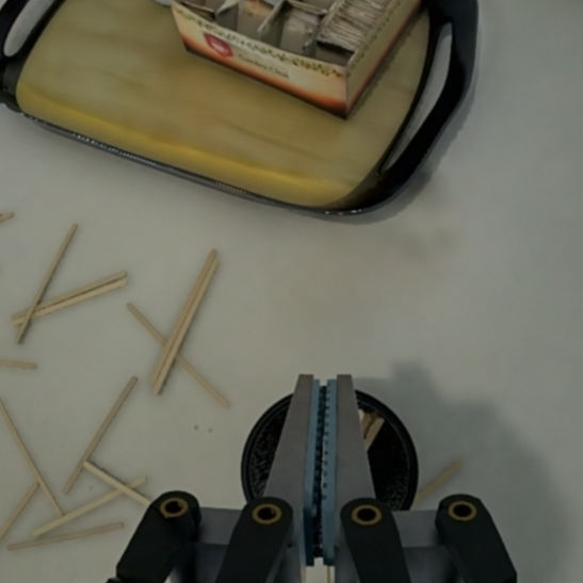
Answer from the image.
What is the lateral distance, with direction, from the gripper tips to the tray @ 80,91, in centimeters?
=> 23.5 centimeters left
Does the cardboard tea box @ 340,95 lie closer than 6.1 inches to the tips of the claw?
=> No
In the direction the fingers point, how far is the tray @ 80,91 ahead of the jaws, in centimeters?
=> 32.3 centimeters
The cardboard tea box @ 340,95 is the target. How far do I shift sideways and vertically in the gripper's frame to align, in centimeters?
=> 0.5 centimeters right, 9.3 centimeters up
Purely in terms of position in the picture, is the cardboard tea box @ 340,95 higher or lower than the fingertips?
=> Higher
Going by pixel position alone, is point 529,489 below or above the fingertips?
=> Below
